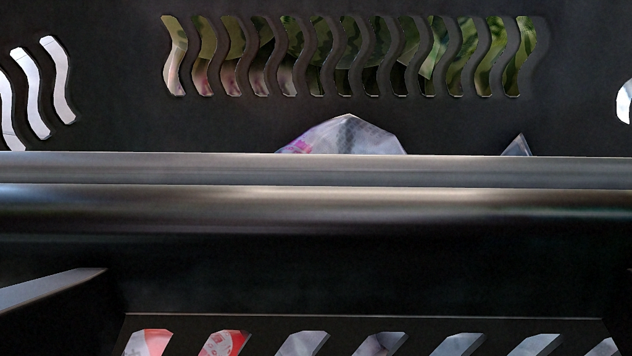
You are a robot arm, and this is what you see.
[request] my fingertips and the spot at pixel [120, 169], less than 10 cm apart?
[reply] Yep
[request] Are my fingertips within 20 cm of the spot at pixel [214, 91]?
[reply] Nope
[request] From the wrist camera, does the spot at pixel [439, 139] show up left or right of the gripper? Reply in plain English.
[reply] For the spot at pixel [439, 139], it's right.
[request] Estimate how far from the lens the spot at pixel [439, 139] is. A rough figure will do. Reply in plain English.
[reply] Maybe 46 cm.
